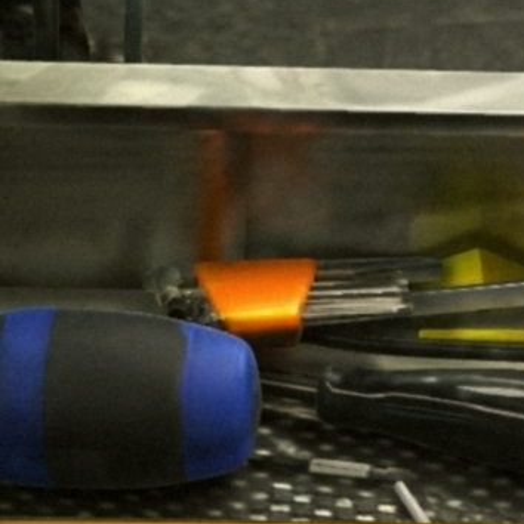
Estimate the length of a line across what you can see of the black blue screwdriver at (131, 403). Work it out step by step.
True size ≈ 3.9 cm
Opposite edges: (131, 312), (131, 488)
Size in pixels = 488 − 312 = 176 px
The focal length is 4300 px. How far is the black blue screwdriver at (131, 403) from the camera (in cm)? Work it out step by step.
Distance from the camera = focal length × true size ÷ size in pixels = 4300 × 3.9 ÷ 176 = 95.3 cm
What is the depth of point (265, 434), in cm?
96.7
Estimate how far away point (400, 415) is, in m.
0.955
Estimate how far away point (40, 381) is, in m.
0.926
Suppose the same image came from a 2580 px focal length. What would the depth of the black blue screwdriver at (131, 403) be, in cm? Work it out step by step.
Distance from the camera = focal length × true size ÷ size in pixels = 2580 × 3.9 ÷ 176 = 57.2 cm
